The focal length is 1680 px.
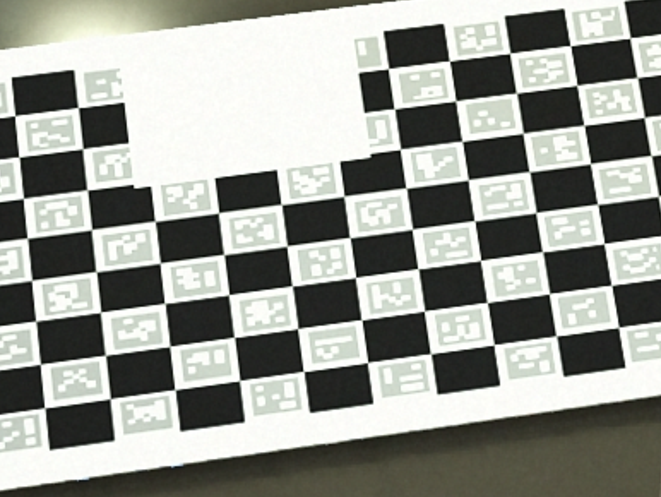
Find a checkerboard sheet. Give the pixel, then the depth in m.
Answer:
(622, 252), 0.486 m

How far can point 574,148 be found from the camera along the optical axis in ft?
1.622

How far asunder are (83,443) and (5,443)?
0.021 m

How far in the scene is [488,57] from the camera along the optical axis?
50.2 cm

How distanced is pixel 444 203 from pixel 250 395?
7.9 centimetres

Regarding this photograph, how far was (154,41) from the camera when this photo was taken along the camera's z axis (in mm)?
505

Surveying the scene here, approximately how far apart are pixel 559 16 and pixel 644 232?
0.071m

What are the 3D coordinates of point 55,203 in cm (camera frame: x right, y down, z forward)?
(-7.9, -1.3, 49.3)

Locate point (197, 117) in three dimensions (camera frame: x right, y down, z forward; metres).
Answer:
(-0.039, -0.038, 0.499)

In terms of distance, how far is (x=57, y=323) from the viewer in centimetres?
48.4

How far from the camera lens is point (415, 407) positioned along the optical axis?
0.475m

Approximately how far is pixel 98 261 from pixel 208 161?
43 millimetres

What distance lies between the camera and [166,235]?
490 millimetres

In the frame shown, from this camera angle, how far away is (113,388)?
47.9 centimetres

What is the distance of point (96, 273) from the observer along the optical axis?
0.487 meters
